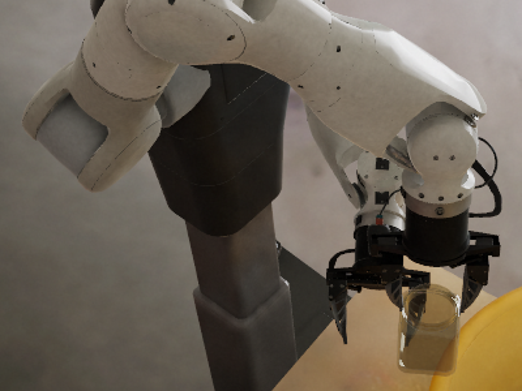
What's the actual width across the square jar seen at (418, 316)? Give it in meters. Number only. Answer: 0.07
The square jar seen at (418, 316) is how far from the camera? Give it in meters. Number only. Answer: 1.38
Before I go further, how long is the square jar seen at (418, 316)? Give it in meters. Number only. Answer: 0.11
